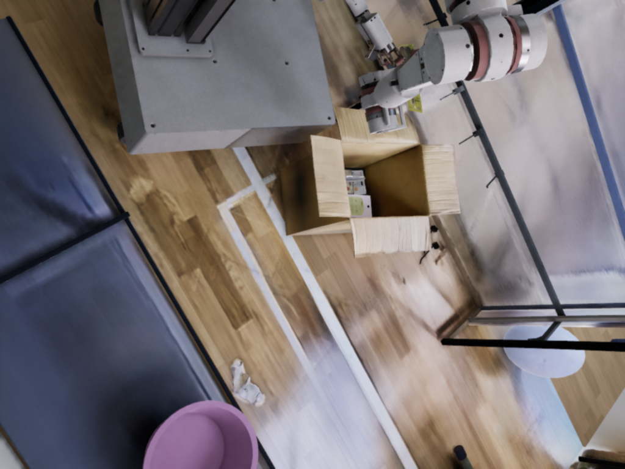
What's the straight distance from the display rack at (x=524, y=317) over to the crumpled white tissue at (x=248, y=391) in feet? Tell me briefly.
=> Just about 3.6 ft.
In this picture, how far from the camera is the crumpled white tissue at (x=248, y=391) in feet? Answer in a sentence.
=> It's about 5.7 ft away.
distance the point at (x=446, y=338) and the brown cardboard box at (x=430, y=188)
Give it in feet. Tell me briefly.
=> Looks like 2.6 ft.
